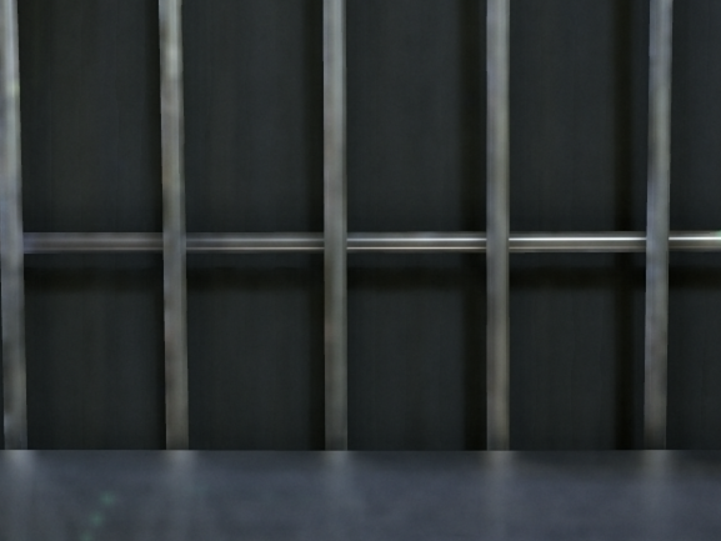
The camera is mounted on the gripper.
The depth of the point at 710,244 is 25.4 cm.
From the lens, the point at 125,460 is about 23.5 cm away.
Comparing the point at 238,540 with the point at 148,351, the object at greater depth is the point at 148,351.
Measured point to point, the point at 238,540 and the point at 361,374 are 11.7 cm apart.
